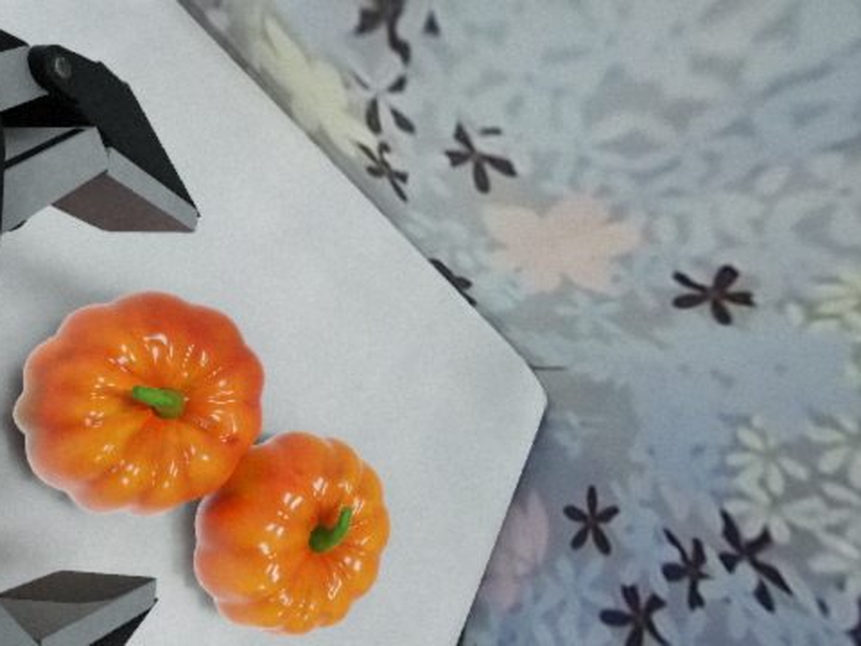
**How far is it, along the gripper's heading, from the fingertips to the spot at pixel (121, 6)?**
About 6.0 centimetres.

**Give the end-effector-frame move to the orange pumpkin located at (135, 372), all three parts.**
Left by 2.6 centimetres, then up by 0.9 centimetres, then forward by 2.7 centimetres.

**need to line the fingers up with the spot at pixel (420, 363), which way, left or right?**
Right.

**how much sideways and how much vertical for the gripper to target the spot at pixel (76, 279)**
Left by 7.7 centimetres, then up by 5.1 centimetres.

**State the lateral offset of the spot at pixel (121, 6) with respect to the gripper tips.**
Left by 7.1 centimetres.

